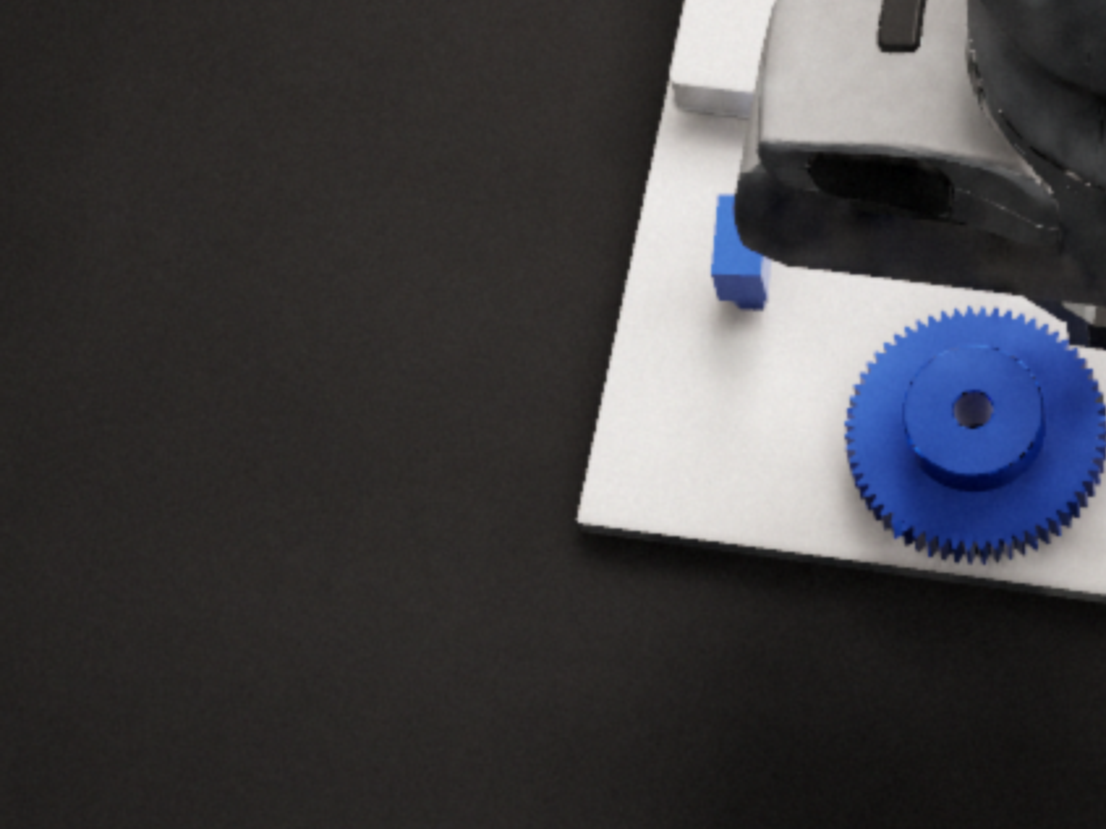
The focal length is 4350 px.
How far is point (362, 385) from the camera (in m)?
1.065
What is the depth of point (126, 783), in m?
1.031
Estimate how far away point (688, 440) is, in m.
1.045
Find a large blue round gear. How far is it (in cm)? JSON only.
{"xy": [1010, 380], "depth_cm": 102.2}
